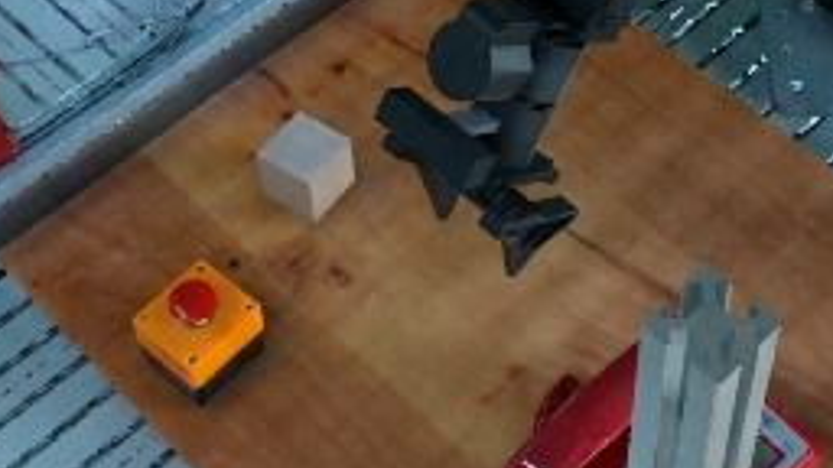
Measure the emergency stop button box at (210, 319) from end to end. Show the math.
Actual size ≈ 9.3 cm
Endpoints: (159, 371), (240, 291)
Apparent size = √((240 - 159)² + (371 - 291)²) = 114 px
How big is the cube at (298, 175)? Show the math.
Actual size ≈ 8.2 cm
Endpoints: (277, 201), (334, 132)
Apparent size = √((334 - 277)² + (201 - 132)²) = 89 px
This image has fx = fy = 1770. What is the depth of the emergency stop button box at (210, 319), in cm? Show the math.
Distance from the camera = focal length × actual size / apparent size = 1770 × 9.3 / 114 = 144.4 cm
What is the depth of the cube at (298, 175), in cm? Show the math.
Distance from the camera = focal length × actual size / apparent size = 1770 × 8.2 / 89 = 163.1 cm
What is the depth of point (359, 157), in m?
1.614
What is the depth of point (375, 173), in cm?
160.2
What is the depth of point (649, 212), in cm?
157.4
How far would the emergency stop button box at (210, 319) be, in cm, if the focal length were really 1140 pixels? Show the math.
Distance from the camera = focal length × actual size / apparent size = 1140 × 9.3 / 114 = 93.0 cm
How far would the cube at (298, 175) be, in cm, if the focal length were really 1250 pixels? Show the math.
Distance from the camera = focal length × actual size / apparent size = 1250 × 8.2 / 89 = 115.2 cm
